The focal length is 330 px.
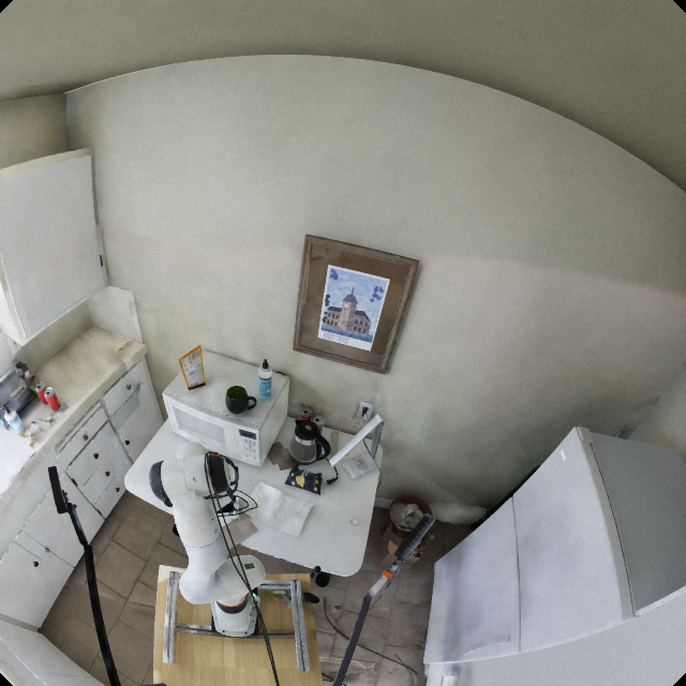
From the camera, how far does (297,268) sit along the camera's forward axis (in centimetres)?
132.6

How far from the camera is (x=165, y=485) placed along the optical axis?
66.2cm

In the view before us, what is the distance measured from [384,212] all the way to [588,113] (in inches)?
31.67

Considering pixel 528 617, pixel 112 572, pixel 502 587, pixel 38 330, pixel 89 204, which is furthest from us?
pixel 112 572

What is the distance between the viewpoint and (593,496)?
0.728 metres

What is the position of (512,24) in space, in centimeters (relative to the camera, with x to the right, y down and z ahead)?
(30.0, -56.2, 32.4)

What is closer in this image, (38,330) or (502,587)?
(502,587)

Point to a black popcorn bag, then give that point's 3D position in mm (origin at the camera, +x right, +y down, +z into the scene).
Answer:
[300,481], at (-202, 661, 1460)

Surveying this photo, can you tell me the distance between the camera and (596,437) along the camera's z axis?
3.055 ft

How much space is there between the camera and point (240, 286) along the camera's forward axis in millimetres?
1432

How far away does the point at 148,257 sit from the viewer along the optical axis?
4.755ft

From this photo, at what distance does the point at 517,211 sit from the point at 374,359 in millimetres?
879

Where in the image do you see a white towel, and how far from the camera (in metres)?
(293, 519), 1.319 metres

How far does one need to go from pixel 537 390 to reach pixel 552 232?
0.770 m

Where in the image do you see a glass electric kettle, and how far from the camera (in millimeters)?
[302,441], 1477 millimeters

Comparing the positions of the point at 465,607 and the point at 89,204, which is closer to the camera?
the point at 465,607

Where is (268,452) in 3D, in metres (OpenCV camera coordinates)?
(-0.384, 0.566, 1.599)

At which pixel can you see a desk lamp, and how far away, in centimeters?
(375,442), 155.7 centimeters

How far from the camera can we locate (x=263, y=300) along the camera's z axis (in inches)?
57.01

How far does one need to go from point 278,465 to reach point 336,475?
295mm

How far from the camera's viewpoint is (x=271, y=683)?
0.678 m
